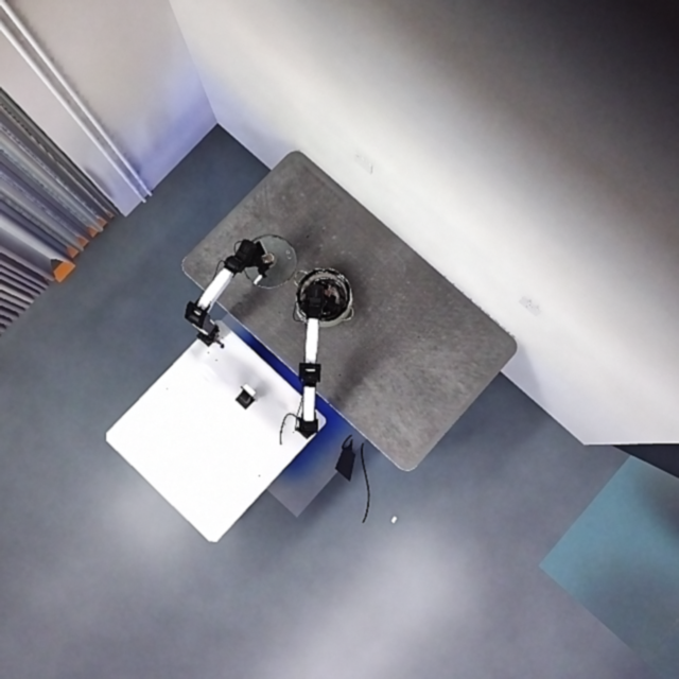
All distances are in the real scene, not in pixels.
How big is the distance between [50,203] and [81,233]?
0.46 m

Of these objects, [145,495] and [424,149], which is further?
[145,495]

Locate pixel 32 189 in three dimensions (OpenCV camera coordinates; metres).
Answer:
(-1.371, -0.670, 3.358)

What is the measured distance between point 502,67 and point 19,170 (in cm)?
240.0

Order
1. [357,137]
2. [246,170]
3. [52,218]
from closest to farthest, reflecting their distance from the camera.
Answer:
1. [357,137]
2. [52,218]
3. [246,170]

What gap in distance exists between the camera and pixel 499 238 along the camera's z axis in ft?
8.31

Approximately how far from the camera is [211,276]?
338.5cm

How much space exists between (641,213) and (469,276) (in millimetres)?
1371

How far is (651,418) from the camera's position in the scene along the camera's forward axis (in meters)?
2.86

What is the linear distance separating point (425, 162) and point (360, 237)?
3.138 ft

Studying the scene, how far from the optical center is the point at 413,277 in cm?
337.5

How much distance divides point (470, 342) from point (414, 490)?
1.04 metres

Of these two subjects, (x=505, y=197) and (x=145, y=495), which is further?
(x=145, y=495)

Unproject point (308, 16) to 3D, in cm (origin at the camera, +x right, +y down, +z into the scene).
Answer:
(-9.3, -96.0, 223.5)

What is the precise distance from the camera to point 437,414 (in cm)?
328.6

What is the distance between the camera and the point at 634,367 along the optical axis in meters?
2.57

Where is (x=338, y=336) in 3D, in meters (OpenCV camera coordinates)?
(-0.002, -0.012, 3.340)

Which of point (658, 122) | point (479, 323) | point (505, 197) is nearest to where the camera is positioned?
point (658, 122)

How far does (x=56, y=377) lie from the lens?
4.09 meters

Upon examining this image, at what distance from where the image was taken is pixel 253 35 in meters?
2.71

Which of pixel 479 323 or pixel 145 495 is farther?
pixel 145 495

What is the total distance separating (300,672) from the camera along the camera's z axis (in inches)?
151.76

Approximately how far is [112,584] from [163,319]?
1416 millimetres
